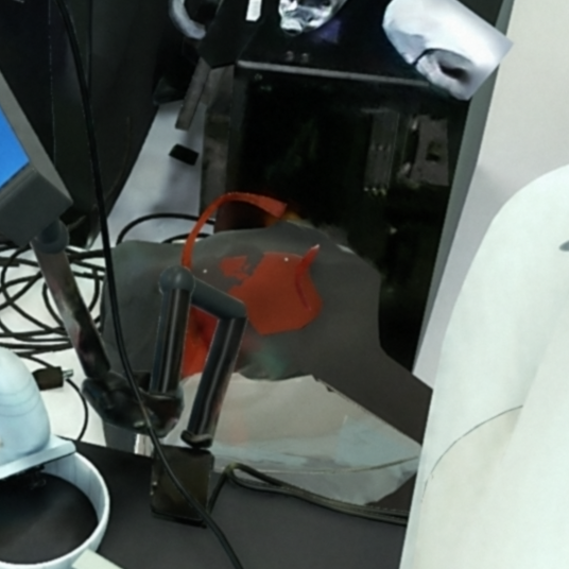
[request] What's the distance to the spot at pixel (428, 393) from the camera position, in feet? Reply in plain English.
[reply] The spot at pixel (428, 393) lies at roughly 5.6 feet from the camera.
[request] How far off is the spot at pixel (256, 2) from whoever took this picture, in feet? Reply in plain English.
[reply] The spot at pixel (256, 2) has a depth from the camera of 5.6 feet.
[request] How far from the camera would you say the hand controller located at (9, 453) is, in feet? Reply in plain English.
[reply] The distance from the camera to the hand controller located at (9, 453) is 2.8 feet.
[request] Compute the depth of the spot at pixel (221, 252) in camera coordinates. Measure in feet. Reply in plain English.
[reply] The camera depth at the spot at pixel (221, 252) is 5.5 feet.
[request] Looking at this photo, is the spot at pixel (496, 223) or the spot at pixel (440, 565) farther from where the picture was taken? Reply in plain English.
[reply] Checking the spot at pixel (496, 223) against the spot at pixel (440, 565), the farther from the camera turns out to be the spot at pixel (496, 223).
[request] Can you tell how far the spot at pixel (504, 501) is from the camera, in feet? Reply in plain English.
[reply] The distance from the camera to the spot at pixel (504, 501) comes out to 1.2 feet.
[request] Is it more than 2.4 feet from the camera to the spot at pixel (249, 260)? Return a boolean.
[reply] true
